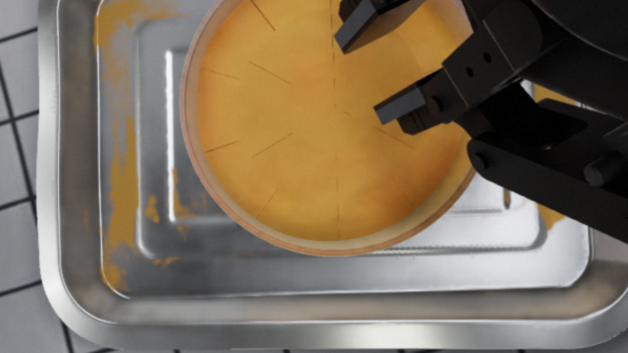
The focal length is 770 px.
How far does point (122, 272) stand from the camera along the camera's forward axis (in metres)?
0.34

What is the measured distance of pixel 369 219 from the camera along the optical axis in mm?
295

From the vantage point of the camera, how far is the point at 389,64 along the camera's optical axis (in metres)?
0.29

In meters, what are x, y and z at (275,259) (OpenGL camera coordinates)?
(-0.017, -0.036, -0.336)

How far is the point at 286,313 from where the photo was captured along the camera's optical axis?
32.4 centimetres

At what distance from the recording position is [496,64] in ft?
0.53

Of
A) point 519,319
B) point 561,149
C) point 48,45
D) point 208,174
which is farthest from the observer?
point 48,45

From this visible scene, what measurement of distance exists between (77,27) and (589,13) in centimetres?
28.1

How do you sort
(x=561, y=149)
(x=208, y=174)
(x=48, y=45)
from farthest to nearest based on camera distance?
(x=48, y=45)
(x=208, y=174)
(x=561, y=149)

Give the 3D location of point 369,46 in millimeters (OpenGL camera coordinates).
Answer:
(21, 50, -295)

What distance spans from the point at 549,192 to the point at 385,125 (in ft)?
0.41

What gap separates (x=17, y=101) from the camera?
35.6 cm

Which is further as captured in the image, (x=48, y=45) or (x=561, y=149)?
(x=48, y=45)

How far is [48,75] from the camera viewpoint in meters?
0.34

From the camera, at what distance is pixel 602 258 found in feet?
1.05

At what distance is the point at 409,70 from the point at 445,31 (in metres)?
0.02

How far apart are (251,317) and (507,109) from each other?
0.546 feet

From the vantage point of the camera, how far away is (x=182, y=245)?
340 millimetres

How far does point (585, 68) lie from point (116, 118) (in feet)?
0.80

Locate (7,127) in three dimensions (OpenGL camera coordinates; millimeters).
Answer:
(-145, 23, -355)

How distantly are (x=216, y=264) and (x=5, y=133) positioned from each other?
4.72 inches

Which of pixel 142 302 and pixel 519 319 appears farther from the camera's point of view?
pixel 142 302
